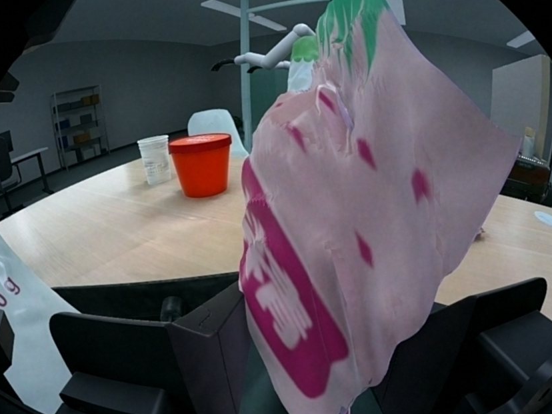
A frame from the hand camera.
Can you tell me whether the spot at (262, 224) or the round tub seen at (195, 176) is closer to the camera?
A. the round tub seen at (195, 176)
B. the spot at (262, 224)
Answer: B
Nearer to camera: the spot at (491, 238), or the white cup seen at (157, 145)?
A. the white cup seen at (157, 145)
B. the spot at (491, 238)
Answer: B
Tell me the distance from the camera to the spot at (111, 228).
A. 276.4 centimeters
B. 36.4 centimeters
C. 71.6 centimeters
D. 140.7 centimeters
Answer: B
Which is nearer to us in this shot, the spot at (204, 209) or the spot at (299, 288)?
A. the spot at (299, 288)
B. the spot at (204, 209)
Answer: A
